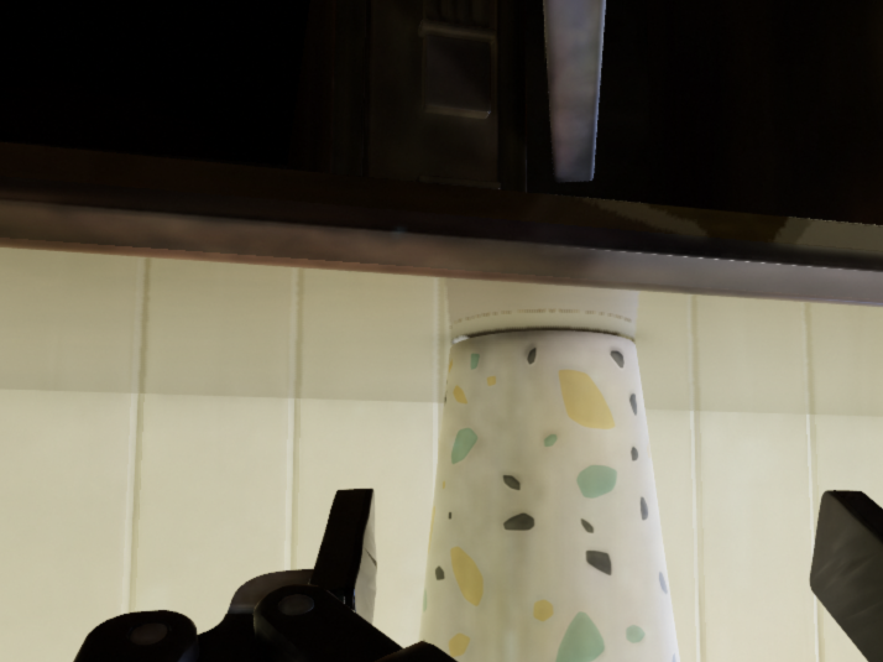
Q1. In the gripper's own coordinates, how far up or down is the spot at pixel [751, 598] from its approach axis?
A1. Down by 20.3 cm.

Q2. Left or right of the claw is the spot at pixel [8, 431]?
A2. Left.

Q3. What lateral correction lines the TCP up with the spot at pixel [751, 598]?
A3. Right by 16.6 cm.

Q4. Question for the scene: gripper goes 60 cm ahead in its facing direction — is the spot at pixel [8, 431] still beyond it? True or false?
A4. False.

Q5. What's the camera's distance to the spot at pixel [751, 598]?
A5. 50.8 cm.

